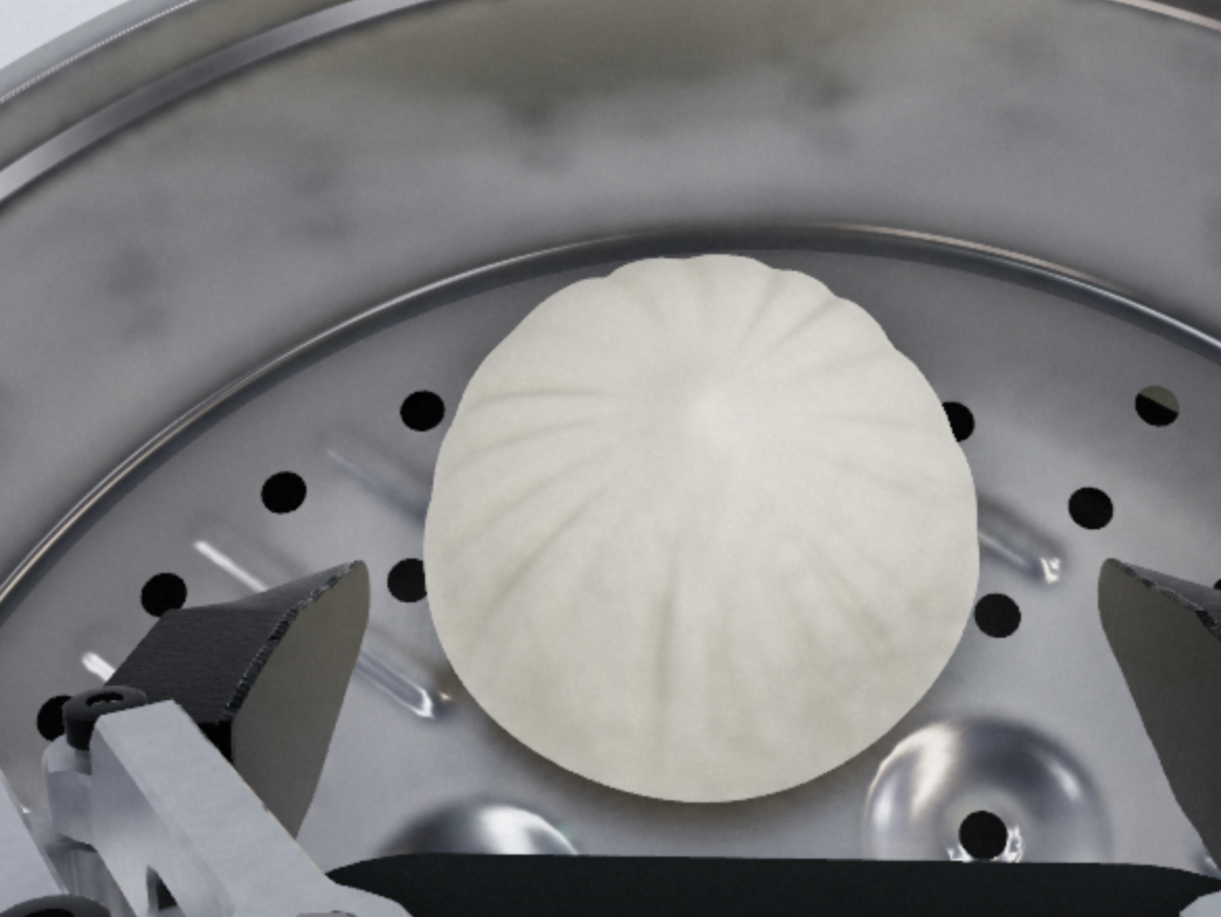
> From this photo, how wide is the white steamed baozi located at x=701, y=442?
7.2 centimeters
